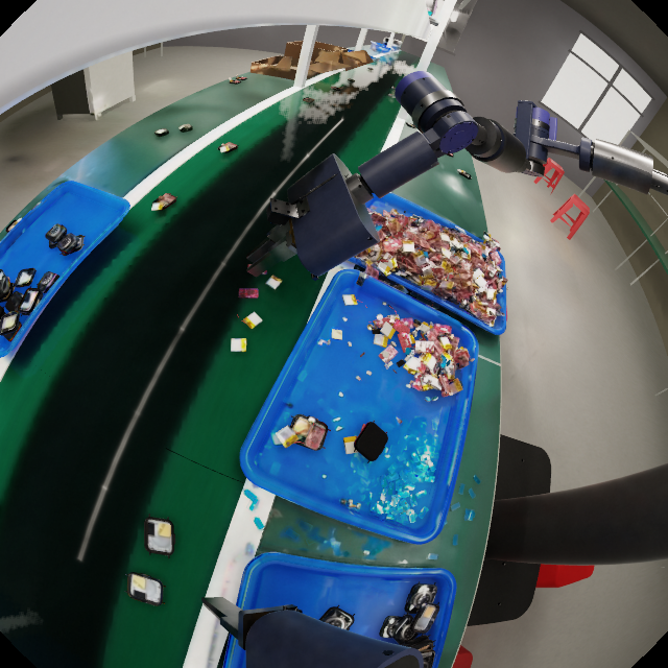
point x=477, y=195 camera depth ... 0.799 metres.
the blue tray located at x=311, y=383 z distance from camera ... 0.379 metres.
depth to point x=237, y=342 ... 0.387 metres.
sensor-to-point x=602, y=159 distance ... 0.334 metres.
distance camera to point x=299, y=267 ... 0.479 metres.
